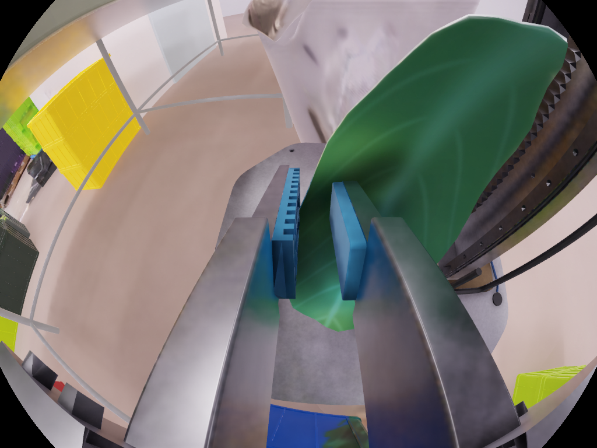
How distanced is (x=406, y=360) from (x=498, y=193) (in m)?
0.32

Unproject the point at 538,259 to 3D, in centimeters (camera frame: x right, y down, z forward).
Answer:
(29.0, 4.3, 16.3)

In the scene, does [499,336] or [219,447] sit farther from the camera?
[499,336]

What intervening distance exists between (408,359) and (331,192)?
0.188ft

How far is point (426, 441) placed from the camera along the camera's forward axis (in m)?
0.01

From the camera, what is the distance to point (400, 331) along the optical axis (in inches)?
0.88

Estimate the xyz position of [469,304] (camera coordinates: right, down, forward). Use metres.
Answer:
(0.314, 0.147, 0.318)

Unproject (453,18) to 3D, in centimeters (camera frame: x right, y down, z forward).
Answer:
(19.9, -26.4, 15.7)

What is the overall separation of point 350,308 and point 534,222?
21.6cm

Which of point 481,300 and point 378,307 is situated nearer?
point 378,307

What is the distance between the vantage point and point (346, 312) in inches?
4.16

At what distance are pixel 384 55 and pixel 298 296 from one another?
361 millimetres

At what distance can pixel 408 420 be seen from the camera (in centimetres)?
1.5

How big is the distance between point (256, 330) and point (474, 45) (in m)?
0.05

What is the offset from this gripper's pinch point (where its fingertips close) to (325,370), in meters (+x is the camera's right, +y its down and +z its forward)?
(0.035, 0.237, 0.210)

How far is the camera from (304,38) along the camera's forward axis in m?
0.32

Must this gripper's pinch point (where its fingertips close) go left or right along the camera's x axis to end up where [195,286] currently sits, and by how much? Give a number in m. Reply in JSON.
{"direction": "left", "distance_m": 0.017}

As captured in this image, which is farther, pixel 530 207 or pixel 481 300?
pixel 481 300

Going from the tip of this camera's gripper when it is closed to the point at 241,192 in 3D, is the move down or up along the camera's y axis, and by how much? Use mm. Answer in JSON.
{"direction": "up", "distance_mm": 53}

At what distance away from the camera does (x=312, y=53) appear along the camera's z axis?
1.132 ft

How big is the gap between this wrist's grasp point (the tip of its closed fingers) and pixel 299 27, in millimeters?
388

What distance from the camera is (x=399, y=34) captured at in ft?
0.70

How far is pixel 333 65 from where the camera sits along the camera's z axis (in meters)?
0.36

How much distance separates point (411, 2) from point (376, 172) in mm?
293

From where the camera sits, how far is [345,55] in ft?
1.05

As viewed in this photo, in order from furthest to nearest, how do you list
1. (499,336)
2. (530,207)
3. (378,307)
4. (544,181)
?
(499,336)
(530,207)
(544,181)
(378,307)

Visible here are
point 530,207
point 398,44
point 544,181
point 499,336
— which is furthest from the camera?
point 499,336
